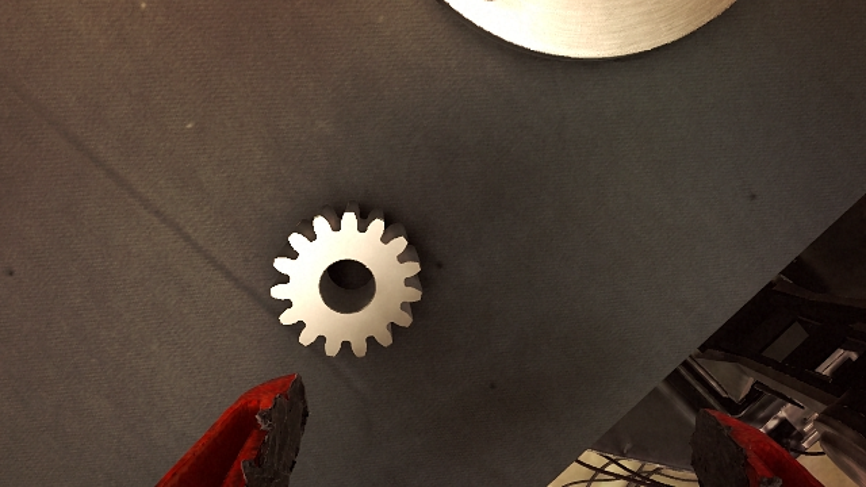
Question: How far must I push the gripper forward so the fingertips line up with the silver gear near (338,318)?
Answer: Approx. 5.9 cm

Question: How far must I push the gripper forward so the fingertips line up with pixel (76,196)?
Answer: Approx. 7.5 cm

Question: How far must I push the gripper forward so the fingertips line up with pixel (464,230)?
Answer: Approx. 9.3 cm

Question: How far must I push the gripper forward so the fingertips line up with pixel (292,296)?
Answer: Approx. 5.7 cm

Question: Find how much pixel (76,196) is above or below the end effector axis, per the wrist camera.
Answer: Up by 1.8 cm

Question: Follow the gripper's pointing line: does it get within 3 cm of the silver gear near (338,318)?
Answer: No

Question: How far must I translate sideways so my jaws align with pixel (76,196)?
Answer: Left by 12.5 cm

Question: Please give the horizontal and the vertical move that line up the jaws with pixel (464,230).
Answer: Left by 0.9 cm, up by 0.4 cm

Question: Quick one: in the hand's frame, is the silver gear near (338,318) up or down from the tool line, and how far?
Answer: Down by 1.1 cm

